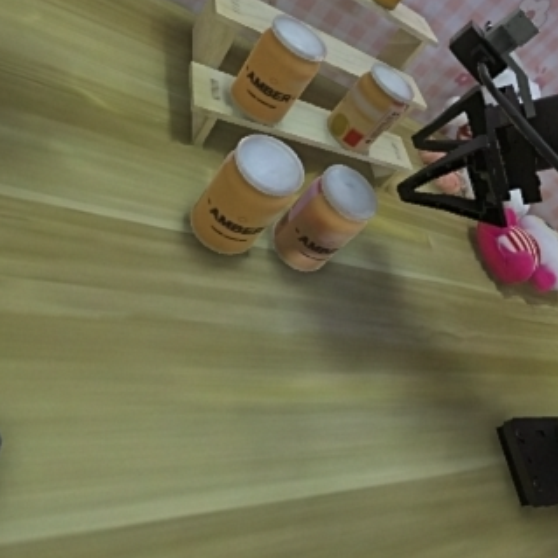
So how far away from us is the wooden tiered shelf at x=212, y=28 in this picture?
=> 41.8 centimetres
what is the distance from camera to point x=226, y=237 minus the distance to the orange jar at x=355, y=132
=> -7.8 centimetres
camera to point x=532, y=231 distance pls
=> 57.9 centimetres
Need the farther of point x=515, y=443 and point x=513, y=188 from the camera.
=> point x=515, y=443
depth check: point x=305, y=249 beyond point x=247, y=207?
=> yes
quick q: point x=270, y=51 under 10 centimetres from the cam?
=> no
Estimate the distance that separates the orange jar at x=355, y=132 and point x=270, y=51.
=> 14.2 centimetres
